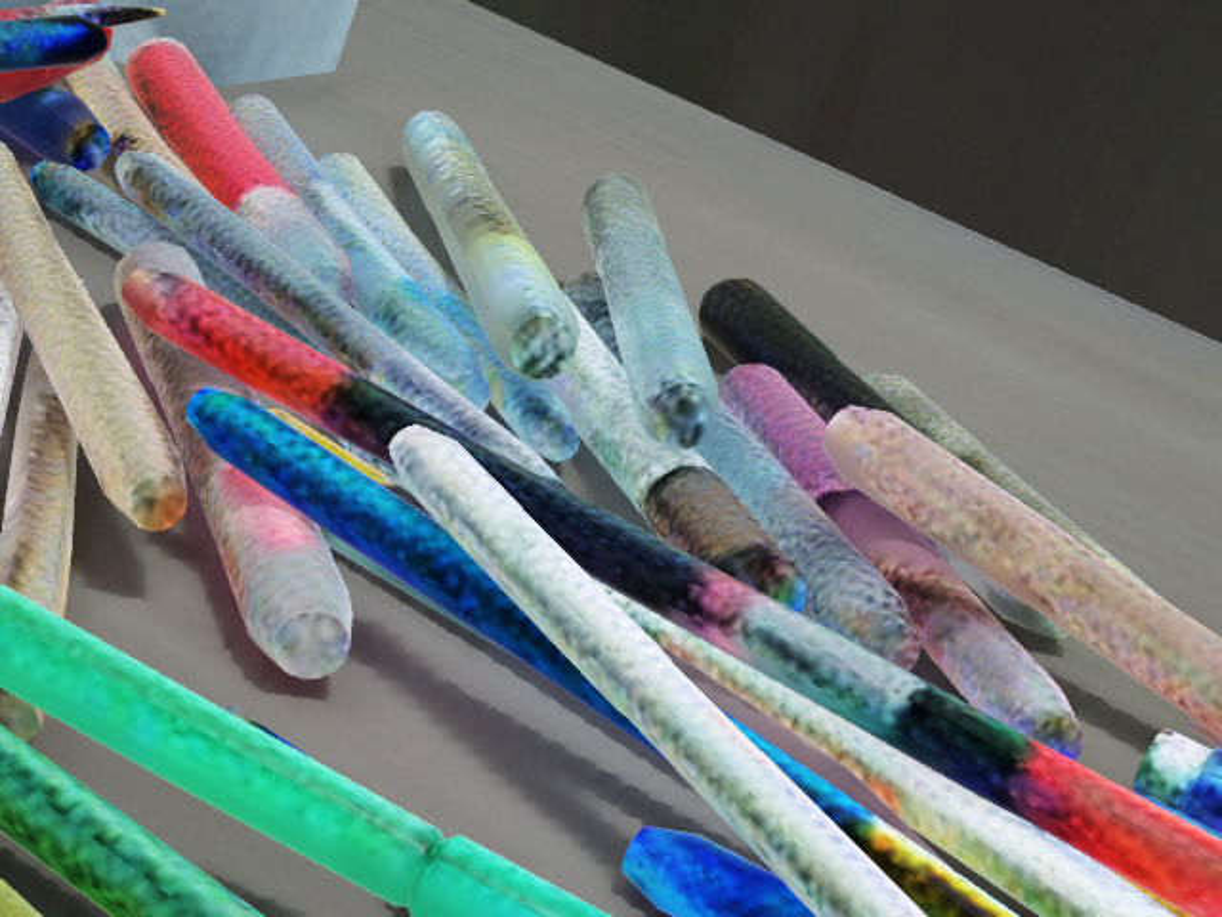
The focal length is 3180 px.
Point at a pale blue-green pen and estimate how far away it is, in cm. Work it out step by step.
Location: (634, 304)
Edges: (613, 321), (685, 301)
Size in pixels = √((685 - 613)² + (321 - 301)²) = 75 px
Physical size ≈ 1.1 cm
Distance from the camera = focal length × physical size / size in pixels = 3180 × 1.1 / 75 = 46.6 cm
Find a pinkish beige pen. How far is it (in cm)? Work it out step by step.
Location: (856, 444)
Edges: (1014, 597), (1060, 529)
Size in pixels = √((1060 - 1014)² + (597 - 529)²) = 82 px
Physical size ≈ 1.1 cm
Distance from the camera = focal length × physical size / size in pixels = 3180 × 1.1 / 82 = 42.7 cm
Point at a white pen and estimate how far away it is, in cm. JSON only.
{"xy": [531, 564], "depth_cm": 32.8}
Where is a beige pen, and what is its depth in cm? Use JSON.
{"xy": [27, 270], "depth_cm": 39.5}
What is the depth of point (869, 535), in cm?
42.3
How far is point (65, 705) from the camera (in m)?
0.280
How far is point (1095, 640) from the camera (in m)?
0.402
